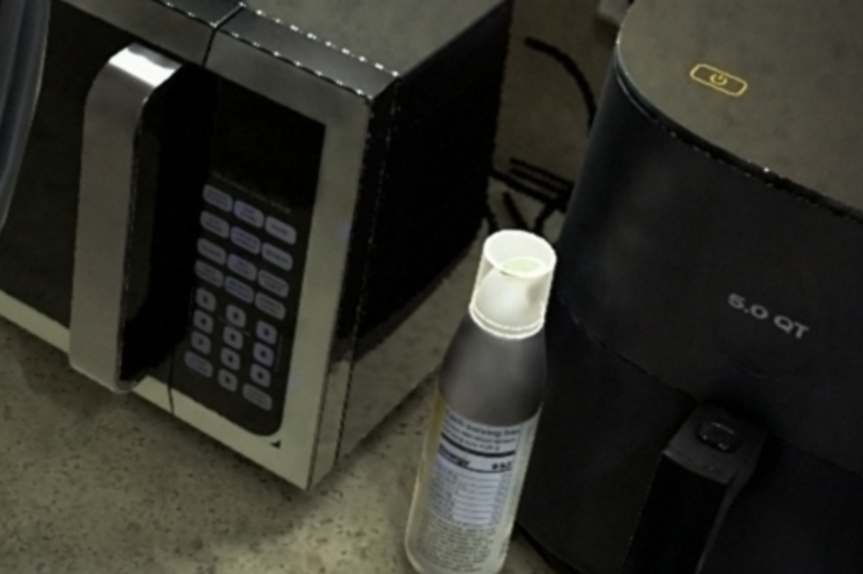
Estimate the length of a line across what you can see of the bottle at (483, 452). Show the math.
True size ≈ 5.2 cm
Edge pixels: (425, 440), (527, 461)
Apparent size = sqrt((527 - 425)^2 + (461 - 440)^2) = 104 px
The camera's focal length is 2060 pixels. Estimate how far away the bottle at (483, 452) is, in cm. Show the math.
Distance = focal length * true size / apparent size = 2060 * 5.2 / 104 = 103.0 cm
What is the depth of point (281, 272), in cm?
102.9
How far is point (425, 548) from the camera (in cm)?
106.9
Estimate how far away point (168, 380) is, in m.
1.115
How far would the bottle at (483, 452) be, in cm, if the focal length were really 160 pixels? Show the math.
Distance = focal length * true size / apparent size = 160 * 5.2 / 104 = 8.0 cm
